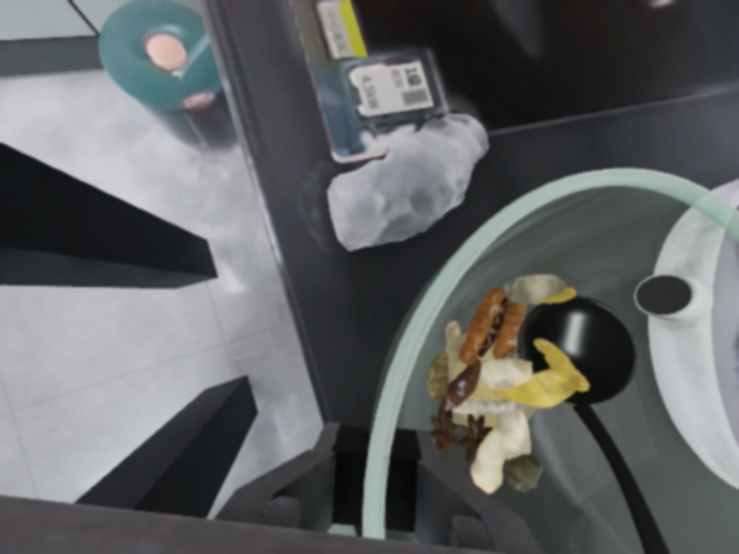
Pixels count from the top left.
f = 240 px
distance camera to the black ladle at (611,367): 5.7 inches
estimated depth of the point at (33,189): 12.8 inches
nearer the camera, the point at (194,55) or the point at (383,191): The point at (383,191)
